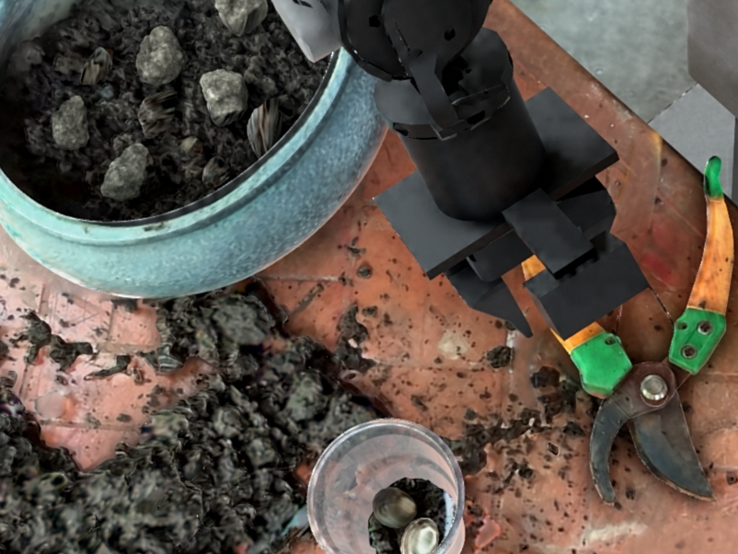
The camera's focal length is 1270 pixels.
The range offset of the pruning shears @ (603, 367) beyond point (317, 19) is 14.8 centimeters.
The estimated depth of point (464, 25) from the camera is 49.6 centimeters.
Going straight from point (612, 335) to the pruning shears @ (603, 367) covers 1.8 centimeters.
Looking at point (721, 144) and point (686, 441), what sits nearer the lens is point (686, 441).
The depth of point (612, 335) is 65.4 centimeters.
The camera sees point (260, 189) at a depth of 65.2 centimeters.
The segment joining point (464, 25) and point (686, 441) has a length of 25.5 centimeters.
